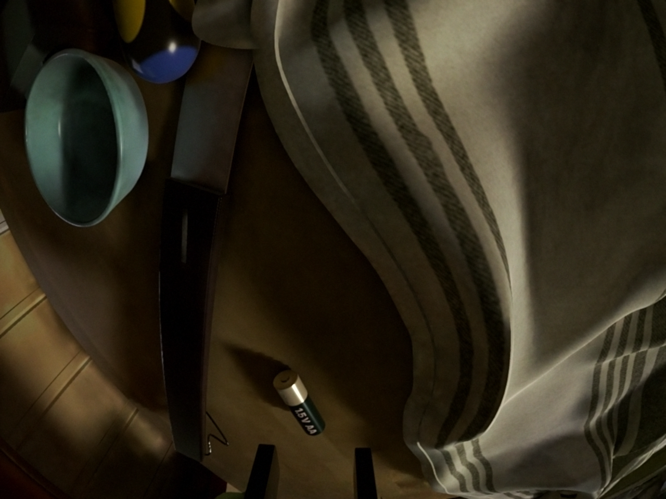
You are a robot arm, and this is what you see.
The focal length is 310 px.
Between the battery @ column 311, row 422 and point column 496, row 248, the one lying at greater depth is the battery @ column 311, row 422.
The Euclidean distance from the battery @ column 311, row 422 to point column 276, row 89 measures 16.6 cm.
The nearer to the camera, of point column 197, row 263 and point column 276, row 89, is point column 276, row 89.
